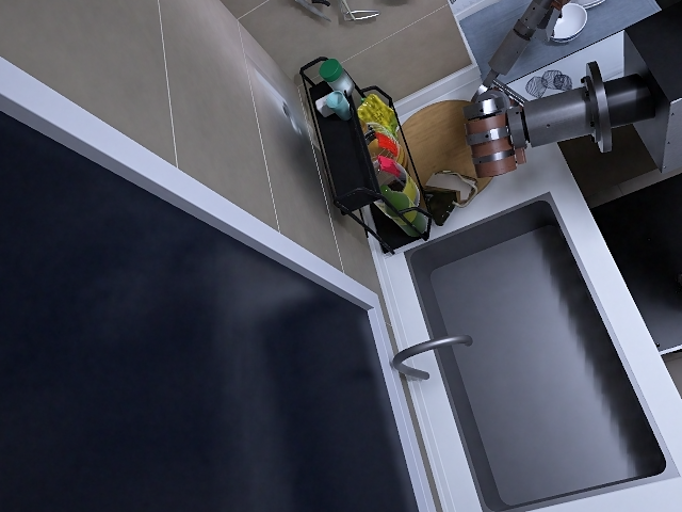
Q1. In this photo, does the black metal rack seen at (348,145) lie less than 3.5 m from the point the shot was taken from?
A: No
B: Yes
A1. B

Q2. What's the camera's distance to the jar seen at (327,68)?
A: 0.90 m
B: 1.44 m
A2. B

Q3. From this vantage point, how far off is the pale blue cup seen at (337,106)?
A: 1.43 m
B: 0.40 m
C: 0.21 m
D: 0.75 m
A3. A

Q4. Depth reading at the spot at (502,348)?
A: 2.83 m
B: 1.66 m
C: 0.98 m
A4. B

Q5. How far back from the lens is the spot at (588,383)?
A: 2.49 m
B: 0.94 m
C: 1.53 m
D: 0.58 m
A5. C

